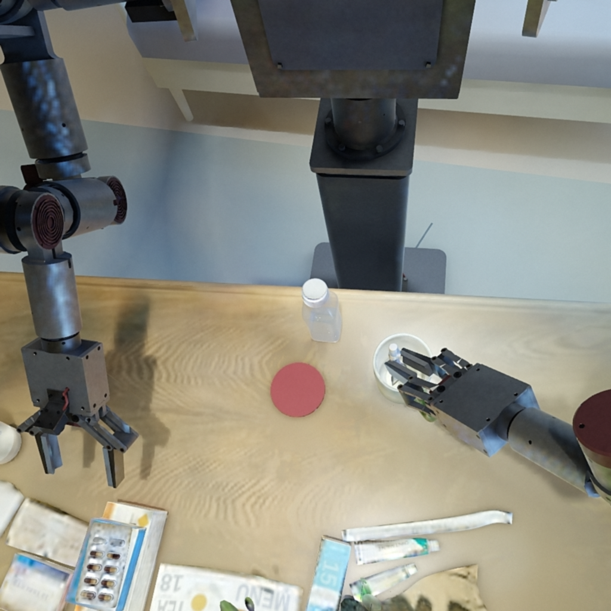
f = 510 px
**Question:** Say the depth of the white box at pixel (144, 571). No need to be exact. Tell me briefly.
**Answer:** The white box at pixel (144, 571) sits about 73 cm away.

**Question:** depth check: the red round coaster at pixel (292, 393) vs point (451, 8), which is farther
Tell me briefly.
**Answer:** It's the red round coaster at pixel (292, 393).

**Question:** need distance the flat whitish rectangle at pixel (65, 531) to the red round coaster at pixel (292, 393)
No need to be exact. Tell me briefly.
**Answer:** They're about 41 cm apart.

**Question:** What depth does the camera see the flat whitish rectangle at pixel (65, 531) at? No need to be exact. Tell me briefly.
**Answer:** The flat whitish rectangle at pixel (65, 531) sits about 80 cm away.

